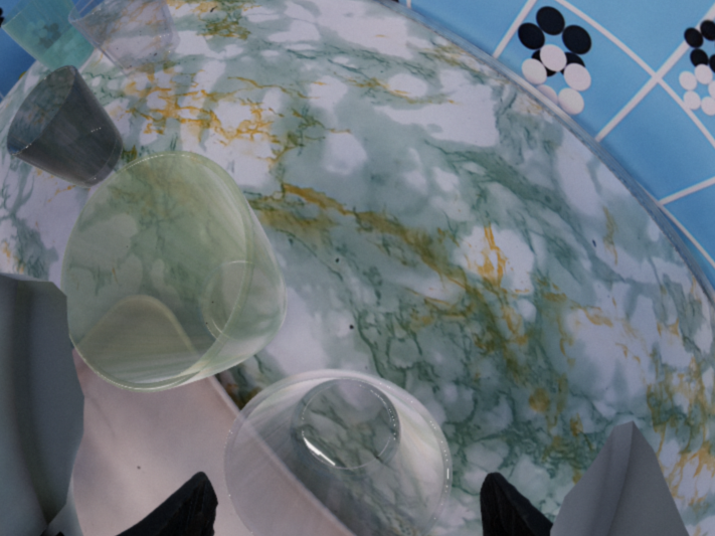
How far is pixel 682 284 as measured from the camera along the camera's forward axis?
17.9 centimetres

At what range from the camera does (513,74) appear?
9.59 inches

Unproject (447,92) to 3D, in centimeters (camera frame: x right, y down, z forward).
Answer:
(6.5, -12.7, 21.4)

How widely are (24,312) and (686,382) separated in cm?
32.3

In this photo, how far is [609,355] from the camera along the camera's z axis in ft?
0.557

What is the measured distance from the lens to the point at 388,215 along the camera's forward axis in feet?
0.631

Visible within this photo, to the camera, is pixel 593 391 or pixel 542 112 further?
pixel 542 112

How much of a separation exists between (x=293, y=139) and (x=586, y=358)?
9.23 inches

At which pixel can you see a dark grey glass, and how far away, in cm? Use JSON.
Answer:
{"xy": [68, 123], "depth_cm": 14.1}

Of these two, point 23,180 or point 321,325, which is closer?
point 321,325

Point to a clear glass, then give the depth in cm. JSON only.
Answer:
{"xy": [384, 460], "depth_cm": 15.2}

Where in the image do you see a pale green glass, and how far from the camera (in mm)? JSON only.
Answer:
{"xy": [144, 282], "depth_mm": 133}

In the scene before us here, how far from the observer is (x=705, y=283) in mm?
197

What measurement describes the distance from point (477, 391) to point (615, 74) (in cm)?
25.5

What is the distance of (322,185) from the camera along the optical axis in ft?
0.648

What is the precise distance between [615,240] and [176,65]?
38.0cm

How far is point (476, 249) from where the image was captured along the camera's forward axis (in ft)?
0.613

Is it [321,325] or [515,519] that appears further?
[321,325]

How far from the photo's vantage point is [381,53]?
22.4 centimetres

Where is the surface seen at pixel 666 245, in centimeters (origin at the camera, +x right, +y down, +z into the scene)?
(24.4, -1.7, 18.6)
